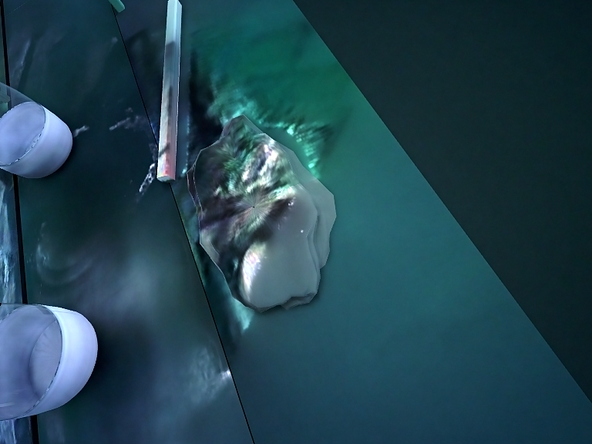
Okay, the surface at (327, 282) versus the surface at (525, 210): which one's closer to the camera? the surface at (327, 282)
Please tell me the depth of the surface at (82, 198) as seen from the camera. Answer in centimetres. 72.3 cm
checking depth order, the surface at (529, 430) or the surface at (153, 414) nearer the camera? the surface at (529, 430)
